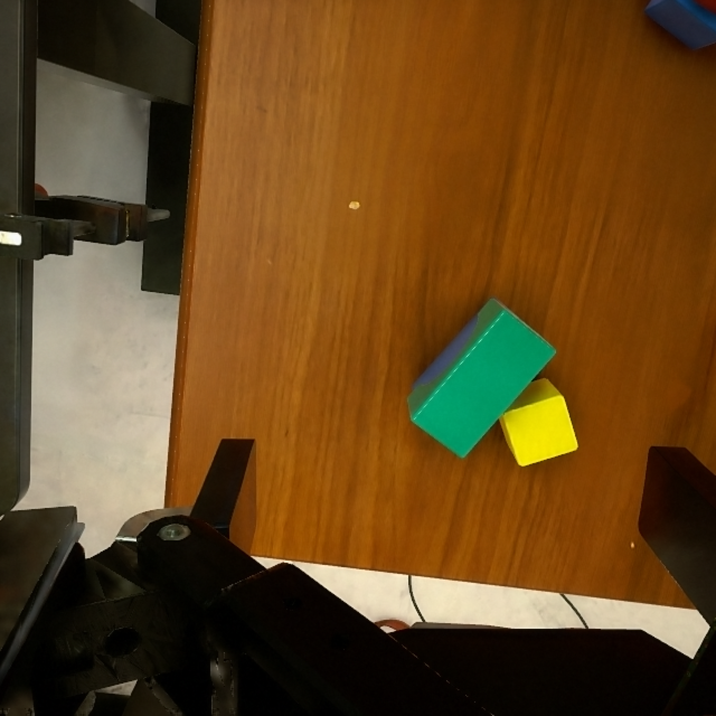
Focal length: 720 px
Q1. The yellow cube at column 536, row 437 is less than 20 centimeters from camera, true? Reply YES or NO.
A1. NO

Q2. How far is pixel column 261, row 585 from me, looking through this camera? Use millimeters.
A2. 91

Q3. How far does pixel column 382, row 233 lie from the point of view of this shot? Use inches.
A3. 13.2

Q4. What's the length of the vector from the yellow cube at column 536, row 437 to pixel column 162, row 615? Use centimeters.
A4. 25.0

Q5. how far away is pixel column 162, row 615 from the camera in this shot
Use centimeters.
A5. 10.6

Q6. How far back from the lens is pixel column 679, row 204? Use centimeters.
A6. 33.3

